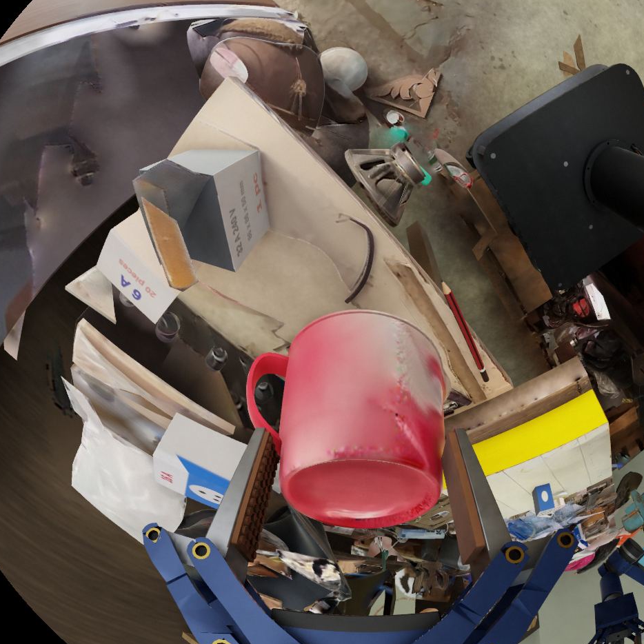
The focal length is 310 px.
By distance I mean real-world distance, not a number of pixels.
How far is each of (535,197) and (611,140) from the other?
263mm

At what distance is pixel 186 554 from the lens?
0.075 m

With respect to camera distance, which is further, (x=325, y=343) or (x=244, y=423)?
(x=244, y=423)

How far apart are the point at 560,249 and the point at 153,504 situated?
36.46 inches

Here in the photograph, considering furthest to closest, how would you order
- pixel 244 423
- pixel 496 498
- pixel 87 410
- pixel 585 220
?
1. pixel 585 220
2. pixel 496 498
3. pixel 244 423
4. pixel 87 410

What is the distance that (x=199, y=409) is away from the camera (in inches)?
9.34

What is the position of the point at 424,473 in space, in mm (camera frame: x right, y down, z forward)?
(39, 61, 110)

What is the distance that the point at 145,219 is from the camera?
6.18 inches

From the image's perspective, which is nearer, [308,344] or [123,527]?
[308,344]

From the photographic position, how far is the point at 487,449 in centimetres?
36.0

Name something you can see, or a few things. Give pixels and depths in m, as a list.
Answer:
- white paper bag (109, 488): 0.226 m
- wooden strip (402, 272): 0.267 m
- red container (378, 471): 0.118 m
- open carton (223, 211): 0.179 m

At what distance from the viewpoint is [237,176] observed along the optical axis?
0.192 m

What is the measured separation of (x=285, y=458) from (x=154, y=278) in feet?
0.533

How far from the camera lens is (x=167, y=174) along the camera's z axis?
0.145 meters

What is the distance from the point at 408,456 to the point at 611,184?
0.718 m

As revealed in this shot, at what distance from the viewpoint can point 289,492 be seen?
0.131 m

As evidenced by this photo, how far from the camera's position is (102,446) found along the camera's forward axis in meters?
0.221

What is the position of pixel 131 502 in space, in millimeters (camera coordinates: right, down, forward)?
(-188, 171, 227)
